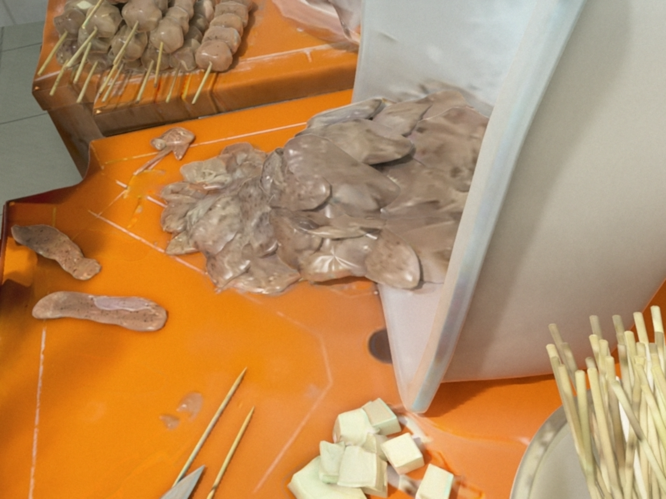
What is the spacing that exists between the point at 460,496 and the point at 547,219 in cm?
23.7

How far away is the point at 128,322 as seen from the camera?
635mm

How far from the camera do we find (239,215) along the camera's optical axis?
26.76 inches

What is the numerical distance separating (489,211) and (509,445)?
256 mm

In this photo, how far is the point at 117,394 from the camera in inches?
23.45

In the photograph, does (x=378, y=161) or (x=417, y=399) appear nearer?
(x=417, y=399)

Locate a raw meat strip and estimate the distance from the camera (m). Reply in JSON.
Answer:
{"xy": [51, 237], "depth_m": 0.712}

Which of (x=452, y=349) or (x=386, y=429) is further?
(x=386, y=429)

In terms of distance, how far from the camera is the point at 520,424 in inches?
21.54

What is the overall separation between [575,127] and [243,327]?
14.62 inches

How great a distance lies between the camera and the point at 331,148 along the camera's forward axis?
63.4 centimetres

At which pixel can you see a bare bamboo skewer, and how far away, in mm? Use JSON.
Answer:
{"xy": [228, 395], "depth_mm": 581}

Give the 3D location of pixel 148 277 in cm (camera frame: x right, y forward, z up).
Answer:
(-18.0, 67.3, -2.8)

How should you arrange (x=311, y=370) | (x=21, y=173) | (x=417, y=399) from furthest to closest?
(x=21, y=173), (x=311, y=370), (x=417, y=399)

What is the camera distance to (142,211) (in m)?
0.731

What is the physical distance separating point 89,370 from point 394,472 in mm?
281

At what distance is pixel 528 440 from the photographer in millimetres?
539

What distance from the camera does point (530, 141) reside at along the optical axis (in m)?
0.346

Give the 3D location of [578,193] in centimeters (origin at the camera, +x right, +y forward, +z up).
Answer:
(13.5, 38.2, 3.1)

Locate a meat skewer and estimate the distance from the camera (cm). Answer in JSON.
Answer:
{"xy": [136, 18], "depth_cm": 81.8}
